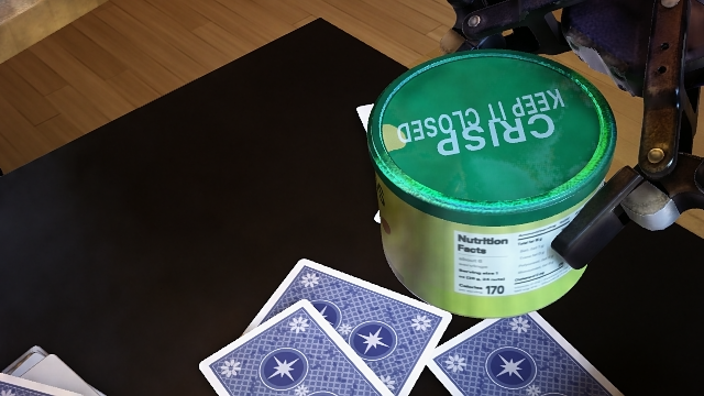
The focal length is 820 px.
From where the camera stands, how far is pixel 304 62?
1.906 feet

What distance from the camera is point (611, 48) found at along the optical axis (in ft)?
0.970

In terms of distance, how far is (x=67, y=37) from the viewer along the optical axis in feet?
6.543

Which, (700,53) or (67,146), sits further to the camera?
(67,146)

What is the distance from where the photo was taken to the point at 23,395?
1.243 ft

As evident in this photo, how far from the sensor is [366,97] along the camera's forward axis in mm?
547

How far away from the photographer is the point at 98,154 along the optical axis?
518 millimetres

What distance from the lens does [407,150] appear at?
28.7 centimetres

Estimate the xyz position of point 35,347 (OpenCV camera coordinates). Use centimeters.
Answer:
(-15.7, 7.4, 40.8)

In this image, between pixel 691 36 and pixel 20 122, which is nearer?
pixel 691 36

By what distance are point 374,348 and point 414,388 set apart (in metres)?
0.028

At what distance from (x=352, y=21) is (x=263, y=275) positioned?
5.322 feet

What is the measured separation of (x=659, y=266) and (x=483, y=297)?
0.171 m

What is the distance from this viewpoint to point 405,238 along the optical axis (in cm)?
29.7

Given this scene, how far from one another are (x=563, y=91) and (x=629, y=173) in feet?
0.141

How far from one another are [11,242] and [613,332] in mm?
329

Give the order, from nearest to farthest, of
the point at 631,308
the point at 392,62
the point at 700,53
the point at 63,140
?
the point at 700,53, the point at 631,308, the point at 392,62, the point at 63,140

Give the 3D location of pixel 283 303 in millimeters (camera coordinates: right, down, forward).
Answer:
(-35, 54, 421)

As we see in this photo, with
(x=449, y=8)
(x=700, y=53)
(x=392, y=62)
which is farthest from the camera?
(x=449, y=8)

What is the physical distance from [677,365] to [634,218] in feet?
0.445

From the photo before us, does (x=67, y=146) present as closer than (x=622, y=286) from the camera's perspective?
No

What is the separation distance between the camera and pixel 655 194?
27.1 cm

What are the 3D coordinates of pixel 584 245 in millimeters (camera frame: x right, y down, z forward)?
(80, 16, 282)
